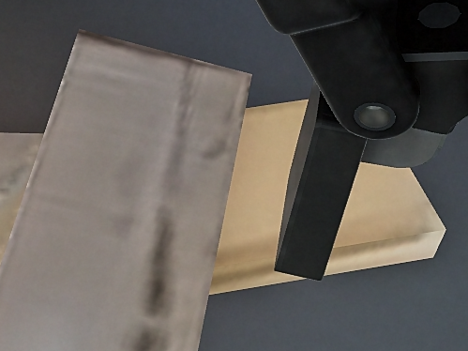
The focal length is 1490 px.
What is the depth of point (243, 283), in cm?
37.5
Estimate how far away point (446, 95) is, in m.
0.212
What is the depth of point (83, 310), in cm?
33.0
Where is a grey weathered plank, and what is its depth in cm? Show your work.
Position in the image: (113, 190)
Opposite edges: (13, 225), (211, 277)
Size in pixels = √((211 - 13)² + (277 - 225)²) = 205 px
Physical size ≈ 4.7 cm
Depth = focal length × physical size / size in pixels = 1490 × 4.7 / 205 = 34.2 cm
